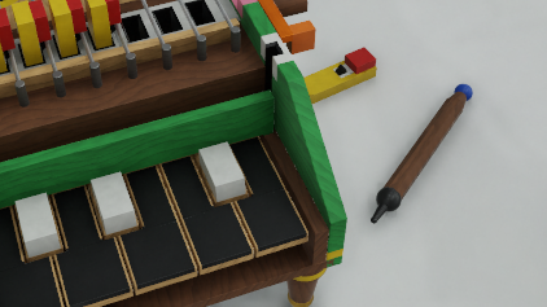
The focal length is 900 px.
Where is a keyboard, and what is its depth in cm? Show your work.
Pixel: (44, 245)
Opposite edges: (104, 134), (146, 291)
Apparent size = sqrt((146 - 104)^2 + (291 - 134)^2) = 163 px
Physical size: about 7.0 cm
Depth = focal length * physical size / apparent size = 900 * 7.0 / 163 = 38.7 cm
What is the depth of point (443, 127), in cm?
51.6
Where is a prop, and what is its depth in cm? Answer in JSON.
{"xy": [441, 125], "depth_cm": 51.6}
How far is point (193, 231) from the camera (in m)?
0.390
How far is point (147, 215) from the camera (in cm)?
39.7
